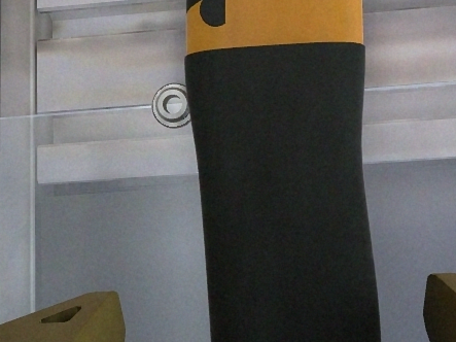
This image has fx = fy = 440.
Point (21, 94), left or right of the fingertips, and how much? -> Maybe 6.8 centimetres to the left.
What's the along-axis gap between the gripper tips and point (21, 94)? -> 4.4 centimetres forward.
